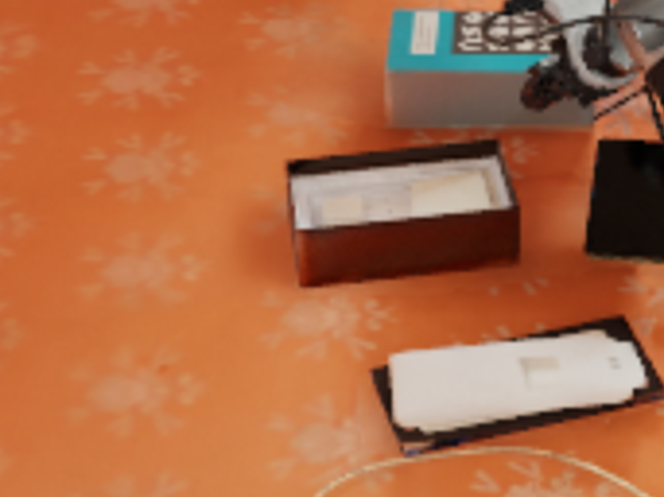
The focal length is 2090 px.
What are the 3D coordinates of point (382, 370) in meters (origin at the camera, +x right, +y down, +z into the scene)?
(0.039, 0.093, 1.612)

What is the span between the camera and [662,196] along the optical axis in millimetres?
1762

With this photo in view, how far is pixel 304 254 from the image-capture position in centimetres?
168.2

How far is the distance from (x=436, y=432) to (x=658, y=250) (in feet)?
0.90

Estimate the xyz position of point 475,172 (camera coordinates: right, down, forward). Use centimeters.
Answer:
(12.0, -6.3, 174.3)

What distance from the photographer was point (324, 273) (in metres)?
1.70

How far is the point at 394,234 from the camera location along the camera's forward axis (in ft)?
5.51

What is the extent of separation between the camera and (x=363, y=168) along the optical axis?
1.75 m

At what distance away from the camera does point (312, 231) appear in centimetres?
166.8

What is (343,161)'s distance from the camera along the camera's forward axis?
1.75 metres

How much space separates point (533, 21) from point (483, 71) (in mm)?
91

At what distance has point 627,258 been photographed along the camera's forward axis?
170.7 cm

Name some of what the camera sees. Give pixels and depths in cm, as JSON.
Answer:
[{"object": "open phone box", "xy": [312, 246], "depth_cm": 167.8}, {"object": "white phone packaging", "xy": [436, 390], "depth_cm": 157.6}, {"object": "smartphone", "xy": [646, 203], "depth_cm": 175.5}]
